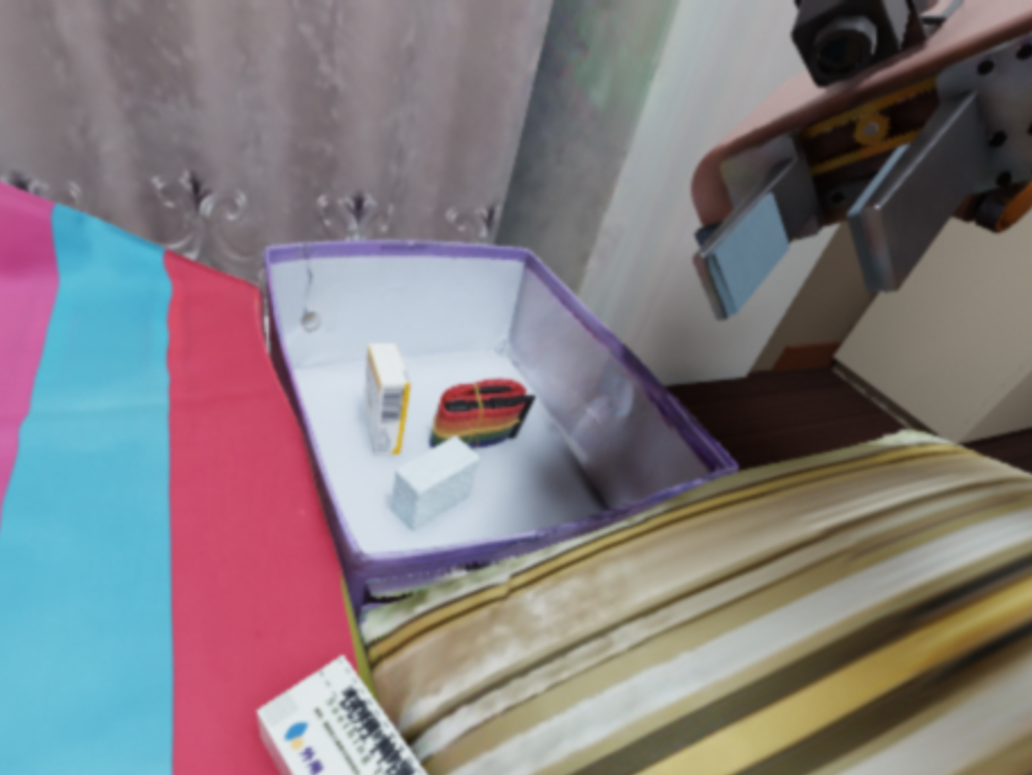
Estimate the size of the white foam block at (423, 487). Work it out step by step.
Physical size ~ 7.4 cm
Edges: (390, 508), (478, 455)
Apparent size = sqrt((478 - 390)**2 + (508 - 455)**2) = 103 px
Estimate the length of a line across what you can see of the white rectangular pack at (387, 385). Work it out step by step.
Physical size ~ 8.8 cm
Edges: (387, 343), (387, 455)
Apparent size = 455 - 343 = 112 px
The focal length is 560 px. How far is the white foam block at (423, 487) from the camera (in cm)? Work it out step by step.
Distance from the camera = focal length * physical size / apparent size = 560 * 7.4 / 103 = 40.2 cm
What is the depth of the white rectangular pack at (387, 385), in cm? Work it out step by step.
Distance from the camera = focal length * physical size / apparent size = 560 * 8.8 / 112 = 44.0 cm
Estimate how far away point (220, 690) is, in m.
0.21
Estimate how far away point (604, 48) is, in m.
0.96
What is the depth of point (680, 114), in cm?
93.2
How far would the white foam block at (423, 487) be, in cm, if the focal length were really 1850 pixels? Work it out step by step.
Distance from the camera = focal length * physical size / apparent size = 1850 * 7.4 / 103 = 132.9 cm
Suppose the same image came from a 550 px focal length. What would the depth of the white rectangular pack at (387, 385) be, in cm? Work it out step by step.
Distance from the camera = focal length * physical size / apparent size = 550 * 8.8 / 112 = 43.2 cm
